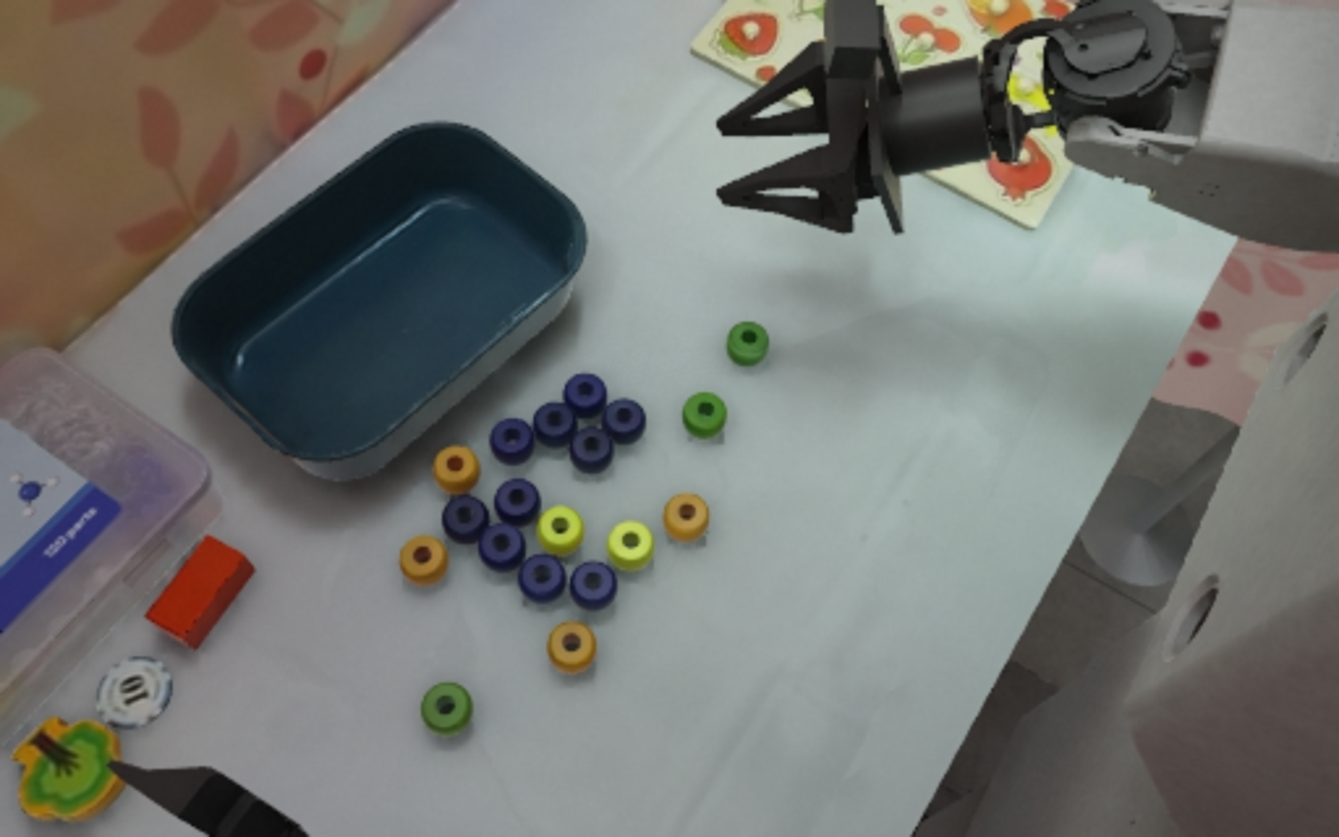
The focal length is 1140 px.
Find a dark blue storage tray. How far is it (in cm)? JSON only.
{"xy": [288, 343], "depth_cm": 73.8}
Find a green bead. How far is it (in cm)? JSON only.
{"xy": [451, 689], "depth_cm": 62.8}
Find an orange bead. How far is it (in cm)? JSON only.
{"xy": [440, 566], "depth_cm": 66.1}
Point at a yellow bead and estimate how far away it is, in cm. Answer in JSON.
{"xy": [623, 537], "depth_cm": 67.9}
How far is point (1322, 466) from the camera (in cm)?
32.6
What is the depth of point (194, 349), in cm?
69.0
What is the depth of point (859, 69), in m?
0.569
